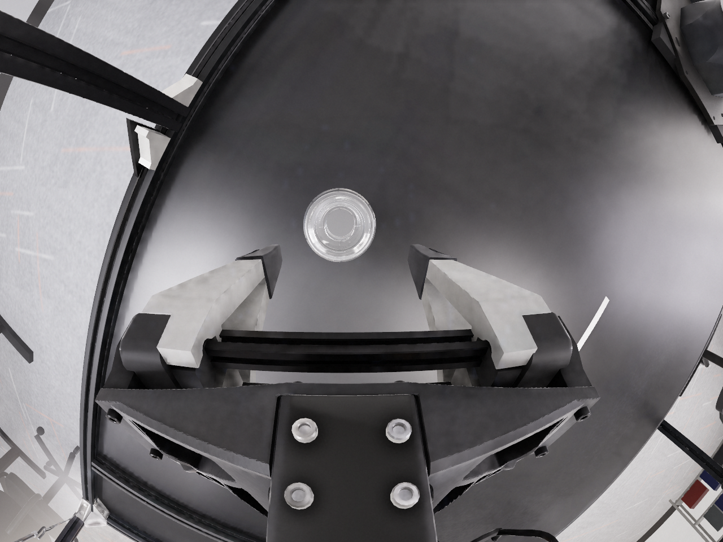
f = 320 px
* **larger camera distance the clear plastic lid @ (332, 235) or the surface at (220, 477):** The clear plastic lid @ (332, 235)
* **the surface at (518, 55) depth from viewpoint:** 20.9 centimeters
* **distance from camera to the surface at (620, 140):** 22.7 centimeters
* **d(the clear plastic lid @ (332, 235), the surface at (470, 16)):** 22.3 centimeters
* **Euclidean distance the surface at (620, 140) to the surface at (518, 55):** 13.6 centimeters
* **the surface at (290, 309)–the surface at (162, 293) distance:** 15.6 centimeters
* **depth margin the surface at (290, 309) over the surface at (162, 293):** 15.5 centimeters
